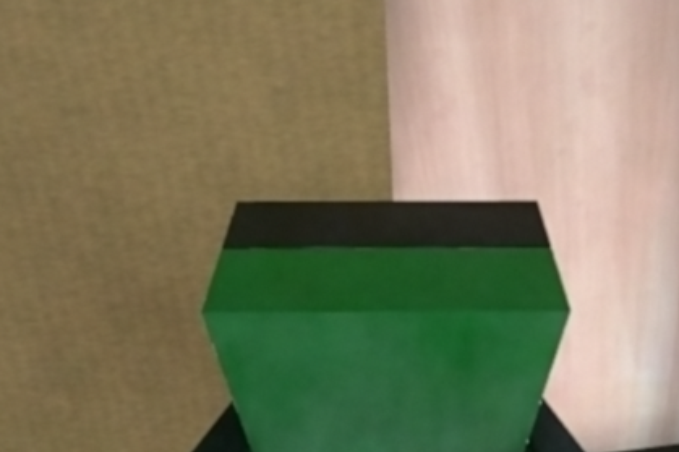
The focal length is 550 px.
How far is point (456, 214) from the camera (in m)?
0.074
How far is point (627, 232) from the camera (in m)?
0.229
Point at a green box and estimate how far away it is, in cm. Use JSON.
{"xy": [342, 315], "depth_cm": 6.2}
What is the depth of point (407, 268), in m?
0.067
